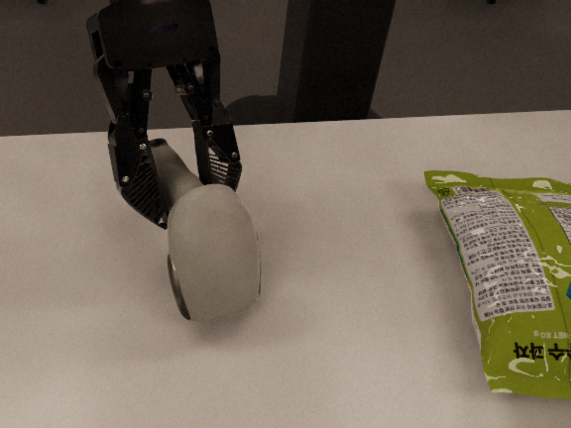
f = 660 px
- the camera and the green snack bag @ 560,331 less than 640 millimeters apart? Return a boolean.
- true
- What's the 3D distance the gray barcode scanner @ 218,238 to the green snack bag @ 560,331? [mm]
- 257 millimeters
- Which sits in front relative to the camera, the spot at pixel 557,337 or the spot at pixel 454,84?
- the spot at pixel 557,337
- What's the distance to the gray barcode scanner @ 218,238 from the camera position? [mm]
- 463 millimeters
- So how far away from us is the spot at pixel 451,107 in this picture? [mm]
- 2160 millimeters
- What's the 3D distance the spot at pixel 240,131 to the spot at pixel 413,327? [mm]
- 285 millimeters
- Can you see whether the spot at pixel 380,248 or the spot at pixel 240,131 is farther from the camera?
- the spot at pixel 240,131
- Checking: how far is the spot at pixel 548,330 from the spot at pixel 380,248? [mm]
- 160 millimeters
